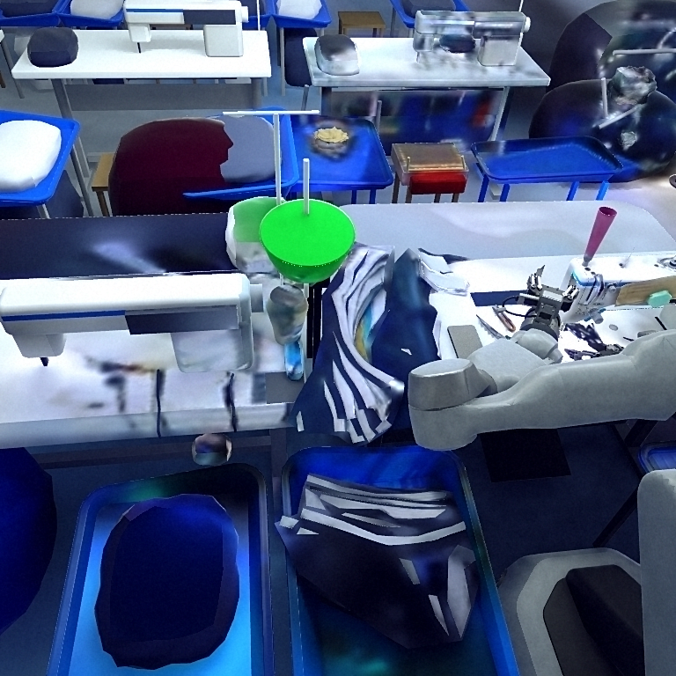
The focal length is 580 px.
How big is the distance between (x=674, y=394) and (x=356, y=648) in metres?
0.814

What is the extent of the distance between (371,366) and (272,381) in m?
0.237

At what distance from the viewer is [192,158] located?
231.4cm

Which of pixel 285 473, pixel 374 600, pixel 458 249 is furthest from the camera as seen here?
pixel 458 249

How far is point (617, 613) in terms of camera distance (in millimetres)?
1276

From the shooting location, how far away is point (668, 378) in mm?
743

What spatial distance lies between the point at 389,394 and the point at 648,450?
755 millimetres

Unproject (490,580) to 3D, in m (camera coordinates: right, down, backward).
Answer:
(0.329, 0.522, -1.248)

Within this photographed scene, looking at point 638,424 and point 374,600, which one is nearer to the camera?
point 374,600

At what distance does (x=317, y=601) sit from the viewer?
124.4cm

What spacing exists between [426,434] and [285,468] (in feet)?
2.101

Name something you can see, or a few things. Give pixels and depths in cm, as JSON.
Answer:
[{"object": "grey cup", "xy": [288, 320], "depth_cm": 136.9}, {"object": "bright green tapered disc", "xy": [316, 248], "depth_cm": 135.1}, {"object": "pink cone", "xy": [599, 232], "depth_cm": 130.2}]

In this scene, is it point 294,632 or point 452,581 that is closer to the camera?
point 294,632

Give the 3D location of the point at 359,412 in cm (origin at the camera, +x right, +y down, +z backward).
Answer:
(4.8, 16.7, -130.3)

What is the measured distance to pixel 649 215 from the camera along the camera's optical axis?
200.9cm

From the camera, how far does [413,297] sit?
156.3 centimetres

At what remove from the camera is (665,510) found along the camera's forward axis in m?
1.058

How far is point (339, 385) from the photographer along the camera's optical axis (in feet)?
4.341
